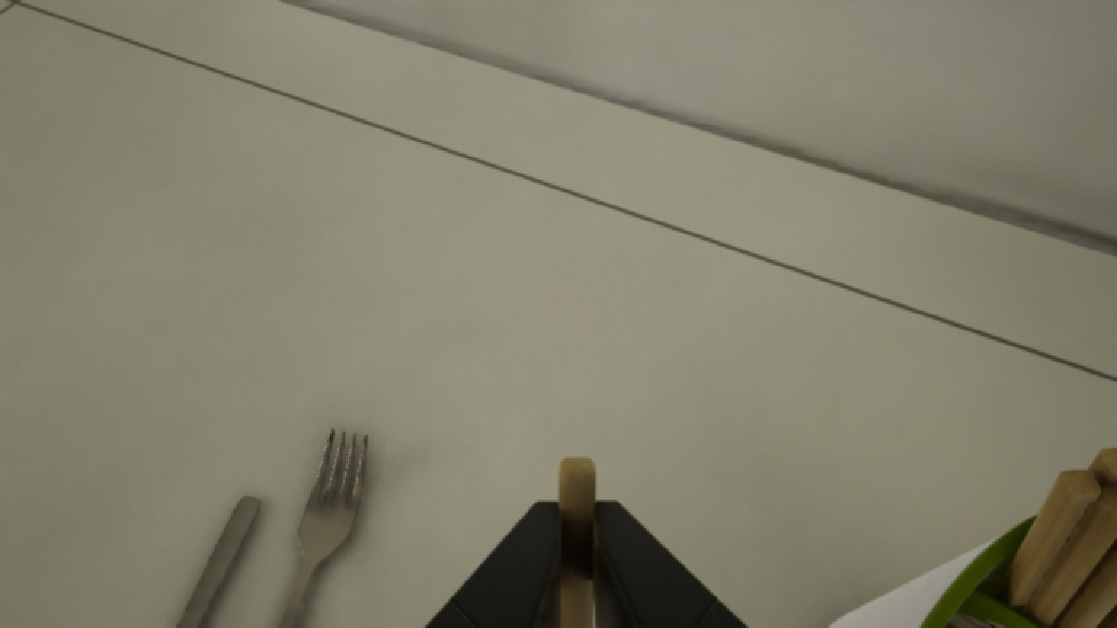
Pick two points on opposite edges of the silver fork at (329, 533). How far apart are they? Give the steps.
Real span ≈ 2.4 cm
Edge pixels: (299, 523), (347, 539)
Apparent span = √((347 - 299)² + (539 - 523)²) = 51 px
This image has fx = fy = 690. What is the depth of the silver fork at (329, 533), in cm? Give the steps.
Distance = focal length · real span / apparent span = 690 · 2.4 / 51 = 32.5 cm
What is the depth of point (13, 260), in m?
0.40
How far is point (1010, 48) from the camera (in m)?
0.35
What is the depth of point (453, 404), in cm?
35.7
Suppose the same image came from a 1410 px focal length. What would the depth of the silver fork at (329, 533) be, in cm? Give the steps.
Distance = focal length · real span / apparent span = 1410 · 2.4 / 51 = 66.4 cm
